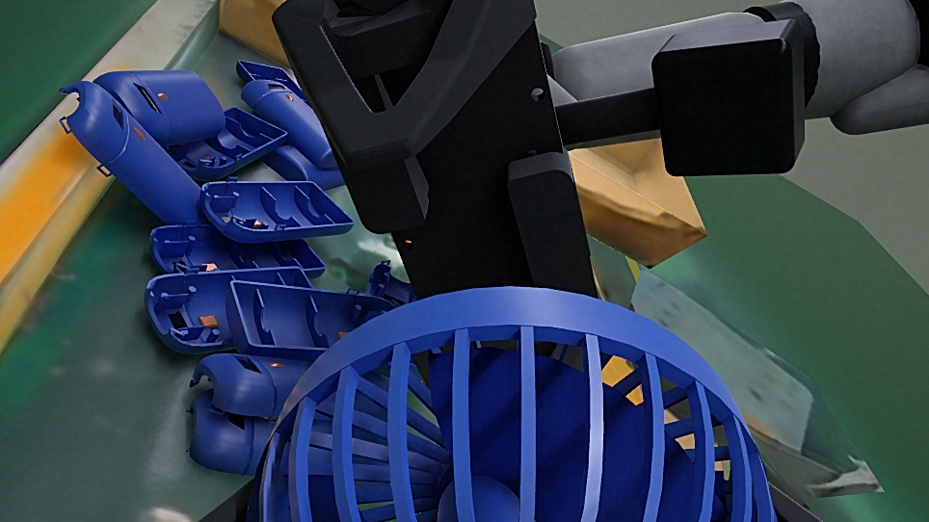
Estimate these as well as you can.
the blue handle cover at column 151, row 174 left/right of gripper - Left
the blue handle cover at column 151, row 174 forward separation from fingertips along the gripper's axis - 262 mm
